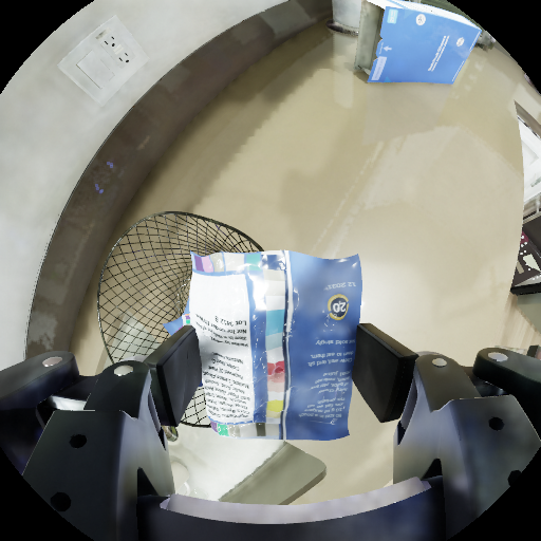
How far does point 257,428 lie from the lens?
0.247 feet

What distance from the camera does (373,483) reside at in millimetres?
186

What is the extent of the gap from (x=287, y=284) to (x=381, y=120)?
1.139 ft

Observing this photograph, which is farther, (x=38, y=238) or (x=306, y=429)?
(x=38, y=238)

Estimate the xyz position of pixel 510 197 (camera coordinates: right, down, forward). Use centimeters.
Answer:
(40.5, -12.4, 20.0)

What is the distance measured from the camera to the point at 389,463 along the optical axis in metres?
0.19

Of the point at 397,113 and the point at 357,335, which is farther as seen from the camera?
the point at 397,113

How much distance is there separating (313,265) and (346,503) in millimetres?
70

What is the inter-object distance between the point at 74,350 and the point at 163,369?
0.49m

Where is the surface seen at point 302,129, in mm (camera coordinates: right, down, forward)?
(48, -210, 283)

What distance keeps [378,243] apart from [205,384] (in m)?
0.24

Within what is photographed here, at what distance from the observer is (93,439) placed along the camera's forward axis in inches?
0.56

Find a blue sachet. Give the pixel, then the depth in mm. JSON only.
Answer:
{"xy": [268, 343], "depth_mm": 73}

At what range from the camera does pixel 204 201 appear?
29.4cm

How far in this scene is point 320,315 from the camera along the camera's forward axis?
0.246ft

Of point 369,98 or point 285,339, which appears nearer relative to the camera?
point 285,339

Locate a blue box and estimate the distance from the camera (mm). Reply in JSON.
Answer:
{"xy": [378, 53], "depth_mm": 199}

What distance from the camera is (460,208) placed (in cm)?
22.2

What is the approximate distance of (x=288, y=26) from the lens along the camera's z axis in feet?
1.02
